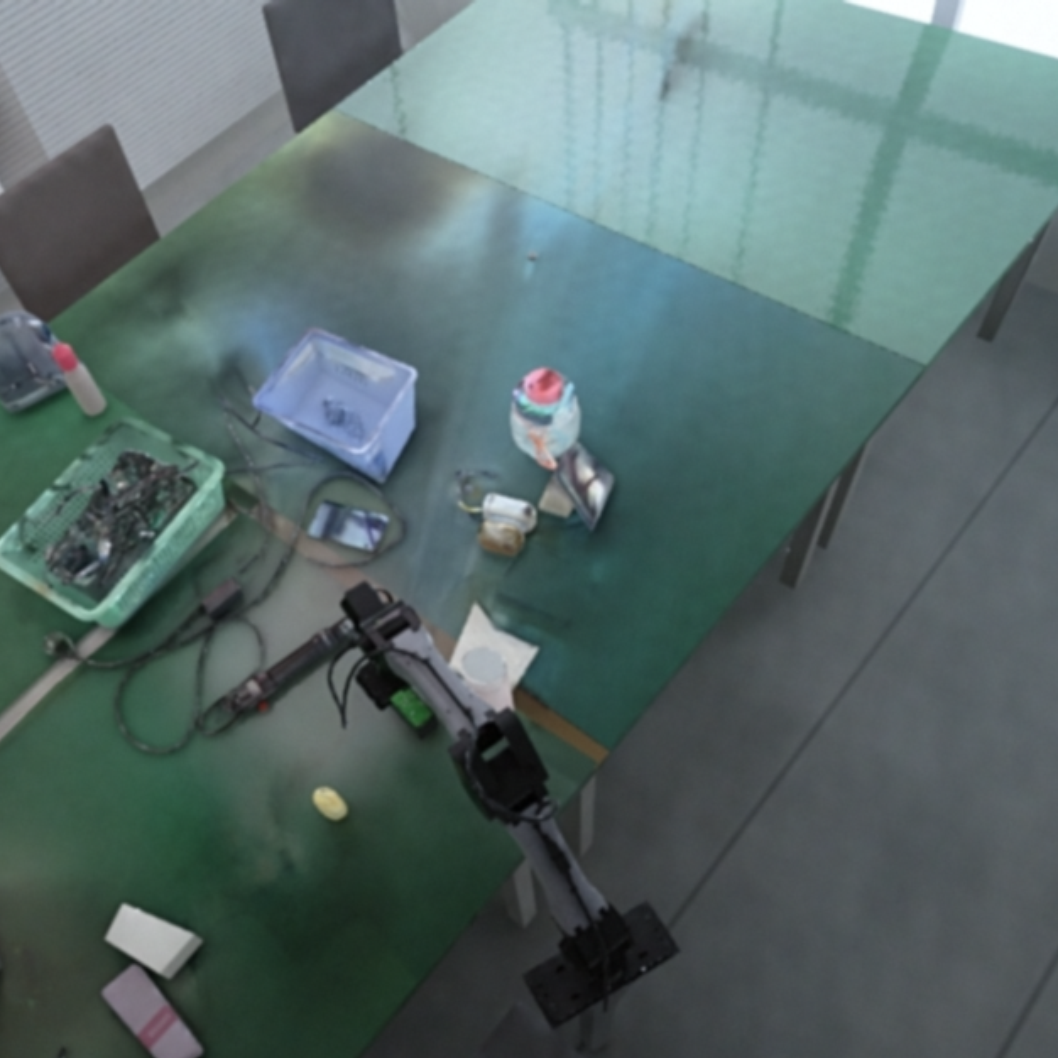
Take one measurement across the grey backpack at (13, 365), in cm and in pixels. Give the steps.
Real span ≈ 20.4 cm
Edge pixels: (3, 314), (22, 408)
Span in pixels = √((22 − 3)² + (408 − 314)²) = 96 px
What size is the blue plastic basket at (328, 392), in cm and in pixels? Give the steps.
Real span ≈ 30.5 cm
Edge pixels: (284, 358), (410, 434)
Span in pixels = √((410 − 284)² + (434 − 358)²) = 147 px
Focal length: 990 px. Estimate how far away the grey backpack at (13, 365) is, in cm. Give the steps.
Depth = focal length × real span / span in pixels = 990 × 20.4 / 96 = 210.4 cm
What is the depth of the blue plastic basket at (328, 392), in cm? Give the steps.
Depth = focal length × real span / span in pixels = 990 × 30.5 / 147 = 205.4 cm
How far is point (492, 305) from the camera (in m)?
2.135
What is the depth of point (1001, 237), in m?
2.023
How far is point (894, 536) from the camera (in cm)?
253.1
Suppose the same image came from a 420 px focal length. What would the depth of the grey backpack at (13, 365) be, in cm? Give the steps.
Depth = focal length × real span / span in pixels = 420 × 20.4 / 96 = 89.2 cm
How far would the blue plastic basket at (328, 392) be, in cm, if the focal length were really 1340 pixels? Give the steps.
Depth = focal length × real span / span in pixels = 1340 × 30.5 / 147 = 278.0 cm
